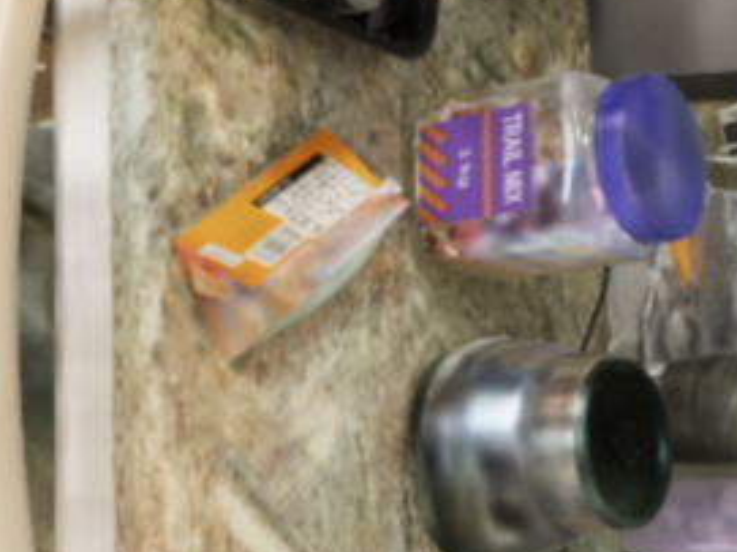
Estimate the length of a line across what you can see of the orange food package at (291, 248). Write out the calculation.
Real span ≈ 8.8 cm
Edge pixels: (244, 185), (328, 297)
Span in the image = √((328 - 244)² + (297 - 185)²) = 140 px
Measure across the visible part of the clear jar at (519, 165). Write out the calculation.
Real span ≈ 13.7 cm
Edge pixels: (501, 87), (544, 274)
Span in the image = √((544 - 501)² + (274 - 87)²) = 192 px
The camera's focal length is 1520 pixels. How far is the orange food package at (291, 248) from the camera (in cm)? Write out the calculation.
Depth = focal length · real span / span in the image = 1520 · 8.8 / 140 = 95.5 cm
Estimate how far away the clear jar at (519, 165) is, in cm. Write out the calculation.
Depth = focal length · real span / span in the image = 1520 · 13.7 / 192 = 108.5 cm
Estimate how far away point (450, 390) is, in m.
1.02
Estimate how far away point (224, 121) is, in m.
0.93
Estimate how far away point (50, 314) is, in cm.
120.6
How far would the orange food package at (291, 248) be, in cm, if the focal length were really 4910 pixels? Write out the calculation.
Depth = focal length · real span / span in the image = 4910 · 8.8 / 140 = 308.6 cm
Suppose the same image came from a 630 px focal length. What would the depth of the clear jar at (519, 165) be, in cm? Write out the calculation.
Depth = focal length · real span / span in the image = 630 · 13.7 / 192 = 45.0 cm
